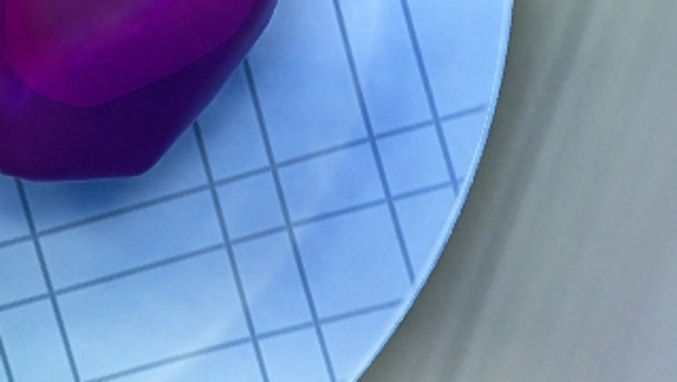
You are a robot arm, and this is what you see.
pixel (474, 232) vs pixel (221, 83) nearer camera:
pixel (221, 83)
pixel (204, 9) vs pixel (217, 151) nearer camera:
pixel (204, 9)
pixel (338, 60) distance from viewpoint:
22 centimetres
point-to-point distance pixel (474, 232)–pixel (289, 372):
5 centimetres
estimated depth of pixel (289, 372):
22 centimetres
